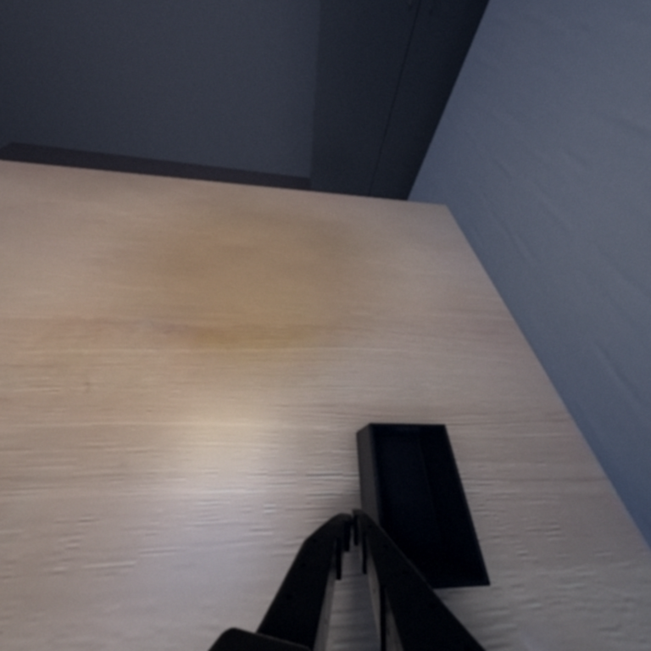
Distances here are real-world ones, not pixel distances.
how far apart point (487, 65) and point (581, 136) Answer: 282 mm
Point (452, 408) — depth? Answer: Maybe 186 mm.
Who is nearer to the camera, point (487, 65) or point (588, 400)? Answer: The closer one is point (588, 400).
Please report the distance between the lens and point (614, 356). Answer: Close to 211 mm.
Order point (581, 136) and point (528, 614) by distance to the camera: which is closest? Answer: That's point (528, 614).
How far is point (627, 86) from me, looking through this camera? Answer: Its depth is about 212 mm.
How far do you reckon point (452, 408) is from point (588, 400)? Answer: Close to 170 mm.
